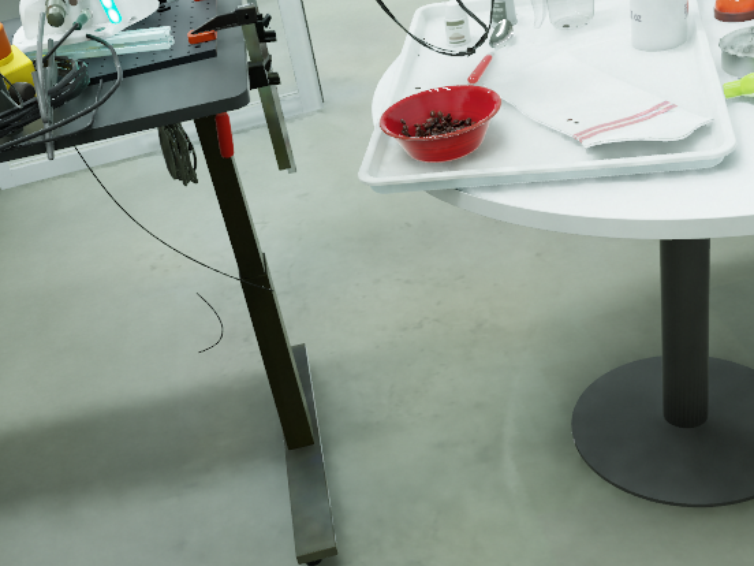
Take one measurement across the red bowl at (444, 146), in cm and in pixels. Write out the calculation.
True size ≈ 14.1 cm
Opposite edges: (385, 133), (494, 115)
Apparent size = √((494 − 385)² + (133 − 115)²) = 110 px
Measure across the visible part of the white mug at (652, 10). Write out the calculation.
True size ≈ 8.0 cm
Opposite edges: (630, 10), (688, 10)
Apparent size = 688 − 630 = 58 px
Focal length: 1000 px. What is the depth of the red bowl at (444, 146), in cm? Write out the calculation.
Distance = focal length × true size ÷ apparent size = 1000 × 14.1 ÷ 110 = 128.2 cm
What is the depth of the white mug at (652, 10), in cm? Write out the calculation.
Distance = focal length × true size ÷ apparent size = 1000 × 8.0 ÷ 58 = 137.9 cm
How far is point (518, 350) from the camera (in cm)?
212.8
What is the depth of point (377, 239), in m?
2.628
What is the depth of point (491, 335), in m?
2.191
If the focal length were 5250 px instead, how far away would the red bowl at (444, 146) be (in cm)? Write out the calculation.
Distance = focal length × true size ÷ apparent size = 5250 × 14.1 ÷ 110 = 673.0 cm
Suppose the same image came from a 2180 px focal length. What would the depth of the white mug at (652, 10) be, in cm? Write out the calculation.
Distance = focal length × true size ÷ apparent size = 2180 × 8.0 ÷ 58 = 300.7 cm
